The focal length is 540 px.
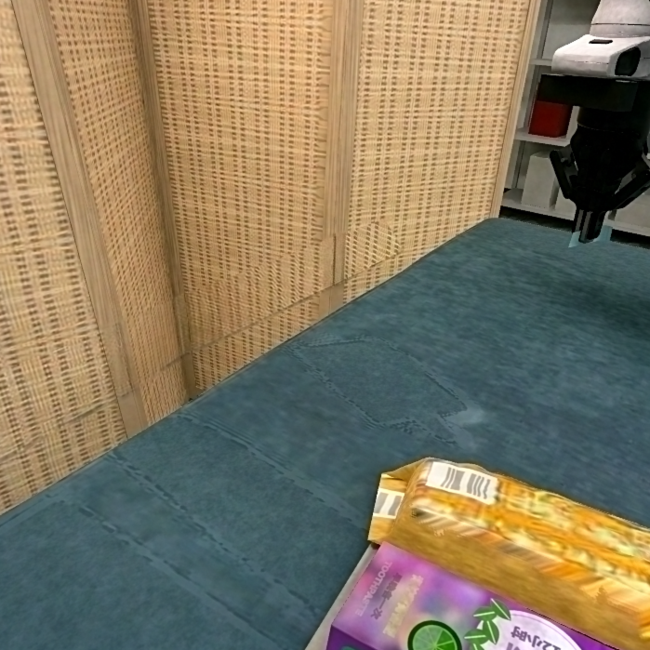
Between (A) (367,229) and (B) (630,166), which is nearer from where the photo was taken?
(B) (630,166)

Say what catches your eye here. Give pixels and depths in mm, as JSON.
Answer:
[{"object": "golden yellow snack package", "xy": [524, 544], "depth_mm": 294}]

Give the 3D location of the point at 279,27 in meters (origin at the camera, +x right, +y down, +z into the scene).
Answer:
(-0.089, -0.600, 1.100)

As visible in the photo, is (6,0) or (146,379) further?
(146,379)

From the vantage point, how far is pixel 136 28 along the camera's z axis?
1.21 meters

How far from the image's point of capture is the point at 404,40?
111.2 centimetres

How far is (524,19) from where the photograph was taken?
4.001 ft

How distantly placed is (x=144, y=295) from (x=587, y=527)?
42.64 inches

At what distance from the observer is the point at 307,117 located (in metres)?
1.16

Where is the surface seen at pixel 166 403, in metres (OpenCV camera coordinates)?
(-0.394, 0.196, 1.395)

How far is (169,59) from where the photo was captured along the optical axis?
4.024ft

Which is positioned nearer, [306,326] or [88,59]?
[88,59]

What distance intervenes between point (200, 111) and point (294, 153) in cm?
24.7

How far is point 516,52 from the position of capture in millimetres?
1248

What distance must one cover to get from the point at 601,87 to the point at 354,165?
2.400 feet

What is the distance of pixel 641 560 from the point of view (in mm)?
282

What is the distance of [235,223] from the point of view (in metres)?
1.35

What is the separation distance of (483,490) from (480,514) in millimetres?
20
